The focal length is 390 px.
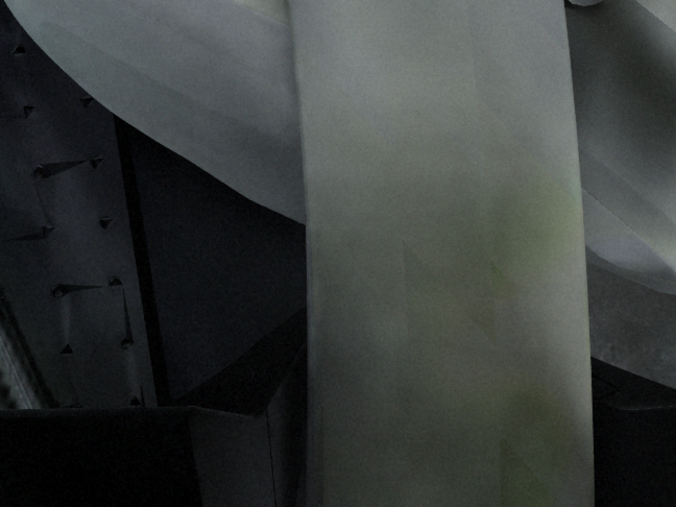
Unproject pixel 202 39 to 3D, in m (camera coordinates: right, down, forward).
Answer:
(-0.024, -0.037, 0.066)

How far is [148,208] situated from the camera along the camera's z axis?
16.9 cm

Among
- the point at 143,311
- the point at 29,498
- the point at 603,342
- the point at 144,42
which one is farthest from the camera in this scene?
the point at 603,342

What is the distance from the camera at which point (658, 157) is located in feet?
0.21

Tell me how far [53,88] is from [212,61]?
13.4cm

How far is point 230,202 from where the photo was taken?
169mm

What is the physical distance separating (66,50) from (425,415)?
0.339 feet

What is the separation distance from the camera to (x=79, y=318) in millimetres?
161

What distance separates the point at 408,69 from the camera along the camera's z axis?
0.05m

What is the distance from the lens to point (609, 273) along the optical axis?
0.95 m

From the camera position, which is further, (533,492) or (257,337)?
(257,337)

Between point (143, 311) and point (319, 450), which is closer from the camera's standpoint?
point (319, 450)

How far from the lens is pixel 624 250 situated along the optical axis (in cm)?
6.9

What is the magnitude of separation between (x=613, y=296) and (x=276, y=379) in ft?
3.67

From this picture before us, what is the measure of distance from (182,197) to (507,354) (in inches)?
6.09

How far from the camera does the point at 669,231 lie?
0.209ft

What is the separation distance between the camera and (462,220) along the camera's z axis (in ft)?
0.16

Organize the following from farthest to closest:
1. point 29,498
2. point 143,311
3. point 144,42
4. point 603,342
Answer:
1. point 603,342
2. point 143,311
3. point 144,42
4. point 29,498

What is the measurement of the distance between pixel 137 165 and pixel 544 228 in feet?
0.56

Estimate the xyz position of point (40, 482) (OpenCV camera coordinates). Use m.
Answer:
(-0.027, 0.021, 0.035)

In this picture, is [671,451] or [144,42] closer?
[671,451]

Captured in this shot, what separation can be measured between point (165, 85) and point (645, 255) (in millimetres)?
95

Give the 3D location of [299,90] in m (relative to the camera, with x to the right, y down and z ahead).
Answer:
(-0.005, -0.021, 0.049)
